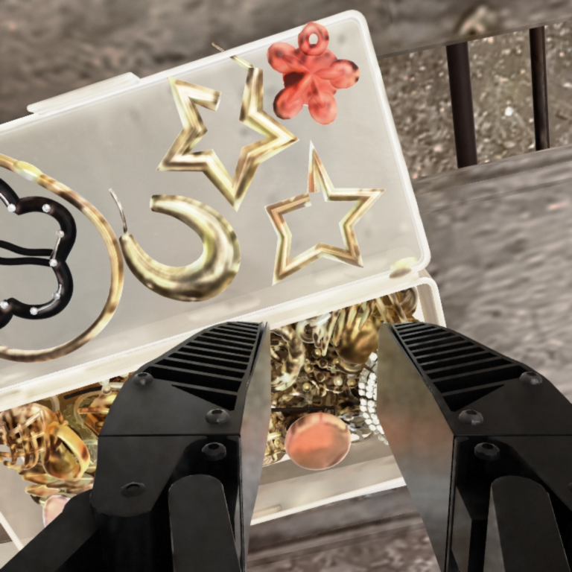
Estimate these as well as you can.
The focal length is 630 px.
<question>From this photo, how wide is the round peach disc at (319, 431)? Roughly is fine. Say it as you would aloud.</question>
<answer>two centimetres</answer>
<question>Can you estimate how far the gold bangle at (83, 206) is from the round peach disc at (319, 431)? Roughly is fine. Say it as you would aloud.</question>
<answer>ten centimetres</answer>
<question>Check which of the gold bangle and the round peach disc at (319, 431) is farther from the camera.</question>
<answer>the round peach disc</answer>
